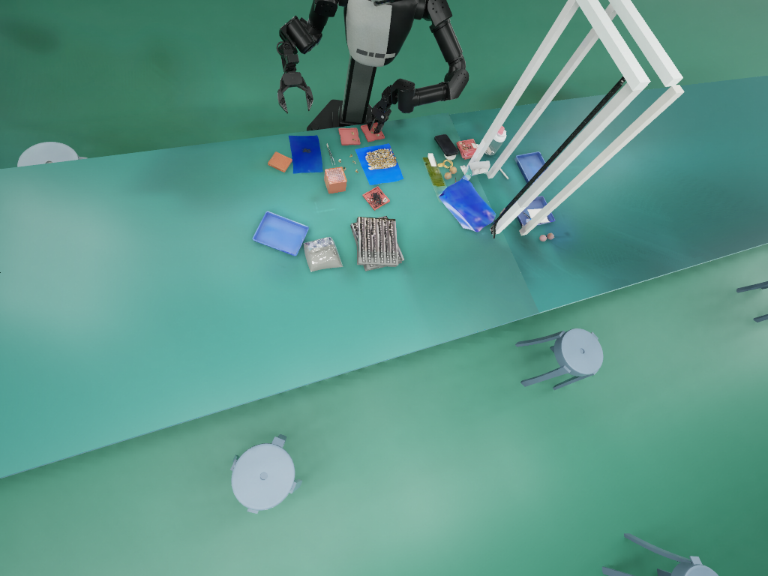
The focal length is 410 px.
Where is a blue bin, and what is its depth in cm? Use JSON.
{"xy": [283, 238], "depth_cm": 185.8}
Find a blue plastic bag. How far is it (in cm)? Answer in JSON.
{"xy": [466, 196], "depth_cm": 214.1}
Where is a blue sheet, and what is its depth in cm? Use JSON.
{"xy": [307, 154], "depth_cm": 204.1}
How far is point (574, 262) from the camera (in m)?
2.143
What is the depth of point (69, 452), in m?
1.414
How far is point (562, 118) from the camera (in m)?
2.517
